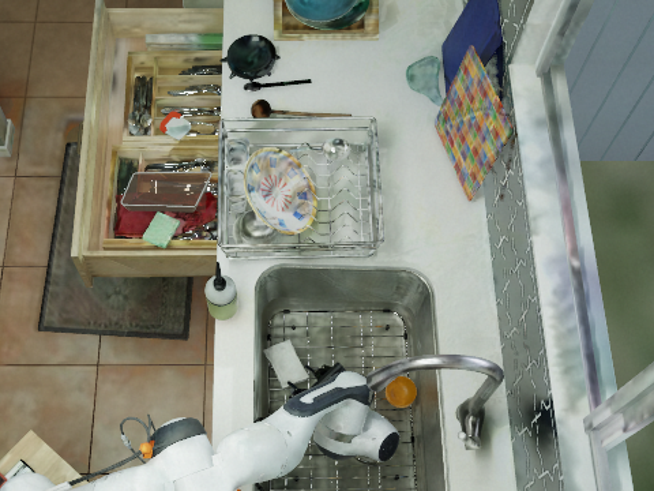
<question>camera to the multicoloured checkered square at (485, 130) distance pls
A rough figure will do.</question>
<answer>2.1 m</answer>
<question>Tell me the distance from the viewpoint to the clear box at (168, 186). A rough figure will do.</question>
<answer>2.3 m</answer>
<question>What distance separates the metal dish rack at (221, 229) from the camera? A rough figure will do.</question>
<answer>2.1 m</answer>
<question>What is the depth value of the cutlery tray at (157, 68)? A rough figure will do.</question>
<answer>2.6 m</answer>
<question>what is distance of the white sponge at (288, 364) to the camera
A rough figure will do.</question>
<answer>2.3 m</answer>
